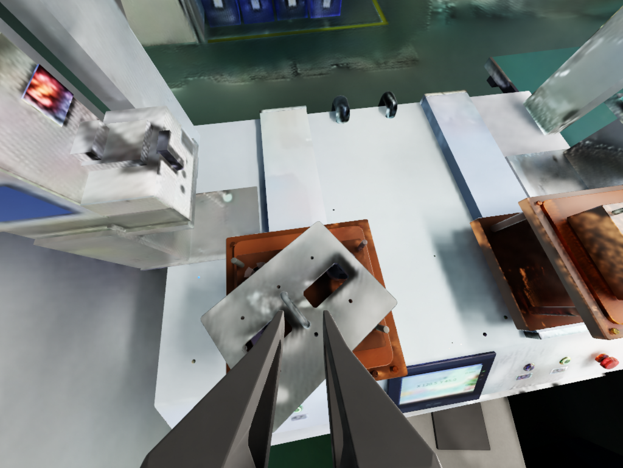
Between the touch screen at x=409, y=394 and the surface at x=244, y=133, the one more in the foreground is the touch screen at x=409, y=394.
The estimated depth of the surface at x=184, y=396 from the camera is 34.0 cm.
The real-world distance between the touch screen at x=409, y=394 and the surface at x=184, y=396 is approximately 41.1 cm.
